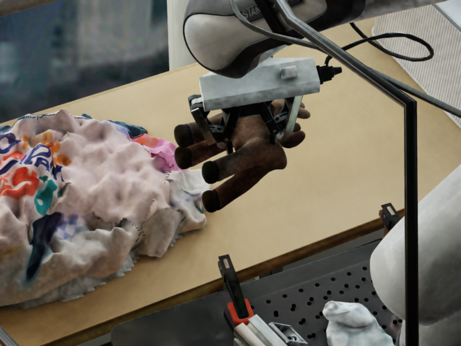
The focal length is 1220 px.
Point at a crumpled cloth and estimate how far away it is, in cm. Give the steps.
Pixel: (76, 265)
Edge pixels: (58, 203), (75, 298)
Apparent size = sqrt((75 - 58)^2 + (298 - 203)^2) = 97 px
Physical size: about 13.8 cm
Distance from the camera = focal length * physical size / apparent size = 1220 * 13.8 / 97 = 173.6 cm
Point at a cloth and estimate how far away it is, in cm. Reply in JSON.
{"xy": [180, 205], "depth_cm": 179.0}
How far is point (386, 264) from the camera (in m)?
1.188
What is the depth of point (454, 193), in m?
1.162
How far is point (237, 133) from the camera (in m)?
1.549
